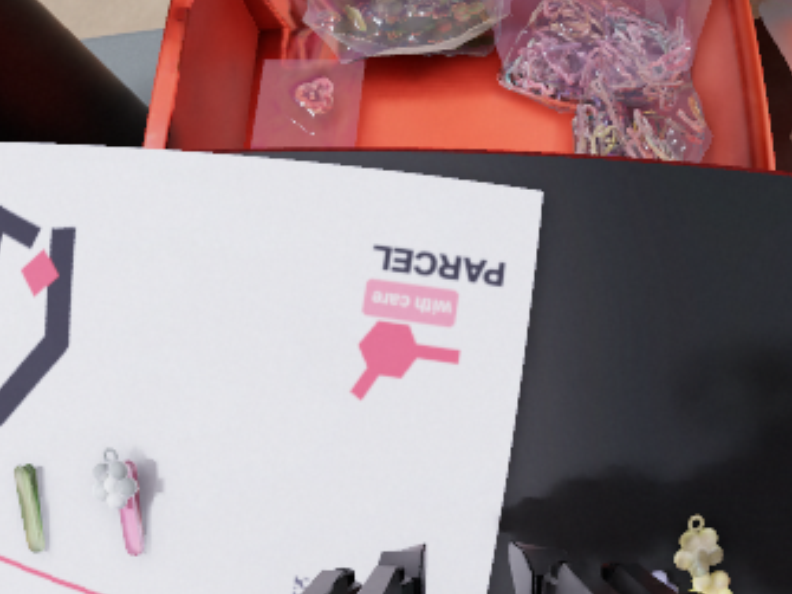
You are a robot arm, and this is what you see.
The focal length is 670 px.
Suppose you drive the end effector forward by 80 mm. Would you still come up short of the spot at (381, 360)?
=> No
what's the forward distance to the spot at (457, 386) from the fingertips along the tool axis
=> The spot at (457, 386) lies ahead of the gripper tips, along the gripper axis, by 49 mm.
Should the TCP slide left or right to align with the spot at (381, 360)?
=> Compared with the jaws, the spot at (381, 360) is off to the left.
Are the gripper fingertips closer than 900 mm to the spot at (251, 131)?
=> Yes
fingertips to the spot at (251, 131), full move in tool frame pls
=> In the end effector's own frame, reaching the spot at (251, 131) takes a move of 155 mm to the left, 247 mm up and 249 mm forward.
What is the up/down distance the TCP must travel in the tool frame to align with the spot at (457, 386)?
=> To line the gripper up with the spot at (457, 386) in its own frame, it must move 57 mm up.
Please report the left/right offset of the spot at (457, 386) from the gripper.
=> Laterally, the spot at (457, 386) lies away from the gripper tips by 3 mm to the left.
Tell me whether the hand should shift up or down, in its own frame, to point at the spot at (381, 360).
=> In the gripper's frame, the vertical direction toward the spot at (381, 360) is up.
